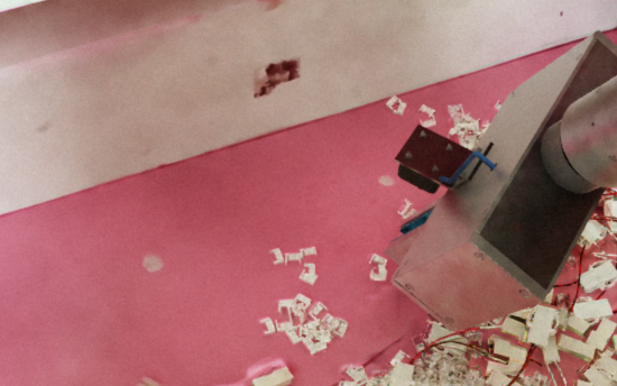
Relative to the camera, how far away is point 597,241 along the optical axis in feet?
2.244

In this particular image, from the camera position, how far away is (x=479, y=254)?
42.6 centimetres

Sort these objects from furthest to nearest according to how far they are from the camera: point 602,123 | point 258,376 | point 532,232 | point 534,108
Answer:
1. point 258,376
2. point 534,108
3. point 532,232
4. point 602,123

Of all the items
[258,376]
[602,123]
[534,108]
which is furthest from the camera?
[258,376]

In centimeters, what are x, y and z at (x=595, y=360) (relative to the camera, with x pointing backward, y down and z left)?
(-63.3, 10.9, -18.7)

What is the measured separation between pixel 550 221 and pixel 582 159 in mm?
35

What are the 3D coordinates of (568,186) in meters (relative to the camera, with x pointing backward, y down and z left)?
(-0.447, -0.003, -0.120)

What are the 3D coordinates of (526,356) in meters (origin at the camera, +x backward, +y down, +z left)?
(-0.644, 0.108, -0.144)

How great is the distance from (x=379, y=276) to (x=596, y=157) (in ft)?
0.952

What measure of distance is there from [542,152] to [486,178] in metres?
0.033

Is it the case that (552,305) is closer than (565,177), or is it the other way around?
(565,177)

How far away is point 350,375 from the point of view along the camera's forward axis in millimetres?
641

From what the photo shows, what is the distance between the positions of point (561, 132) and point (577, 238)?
1.99 inches

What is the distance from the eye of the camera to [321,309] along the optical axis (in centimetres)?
67.3

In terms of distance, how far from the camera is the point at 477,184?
479 mm

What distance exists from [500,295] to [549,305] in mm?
230

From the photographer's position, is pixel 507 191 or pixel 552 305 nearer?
pixel 507 191

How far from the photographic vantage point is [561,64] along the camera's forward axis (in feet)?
1.648

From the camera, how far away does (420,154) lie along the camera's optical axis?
0.521 metres

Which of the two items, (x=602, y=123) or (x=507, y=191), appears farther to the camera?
(x=507, y=191)

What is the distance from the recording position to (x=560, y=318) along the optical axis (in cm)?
64.1

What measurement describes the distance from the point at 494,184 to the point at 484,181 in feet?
0.065

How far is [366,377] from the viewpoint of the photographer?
63.8cm
